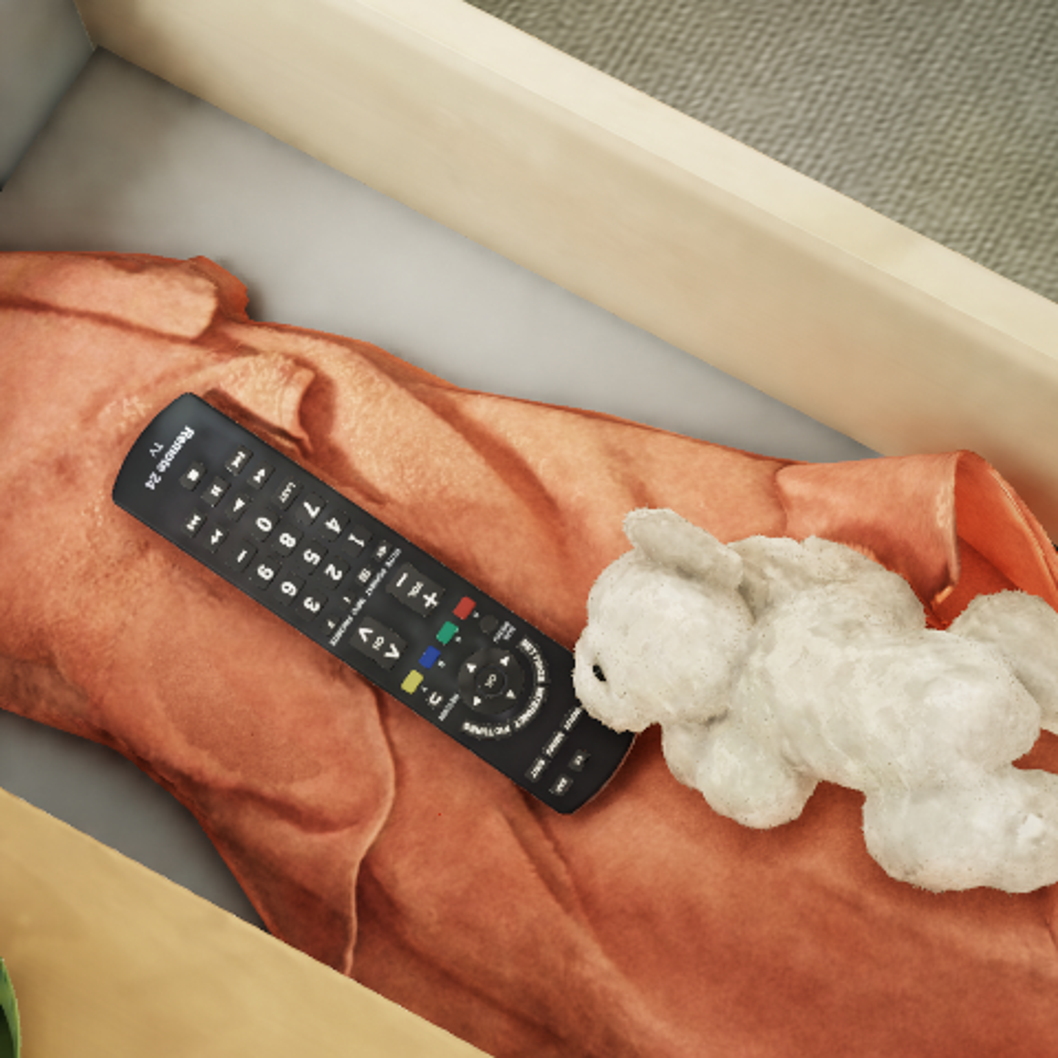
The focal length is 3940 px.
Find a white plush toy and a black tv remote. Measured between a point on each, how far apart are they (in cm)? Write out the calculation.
White plush toy: pixel (743, 699), depth: about 135.3 cm
Black tv remote: pixel (525, 717), depth: about 140.1 cm
Difference across the image: about 7.8 cm
Depth difference = 140.1 - 135.3 = 4.8 cm
Straight-line distance = sqrt(difference across the image^2 + depth difference^2) = sqrt(7.8^2 + 4.8^2) = 9.2 cm
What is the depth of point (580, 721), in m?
1.400
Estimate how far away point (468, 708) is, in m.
1.405
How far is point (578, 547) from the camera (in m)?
1.430
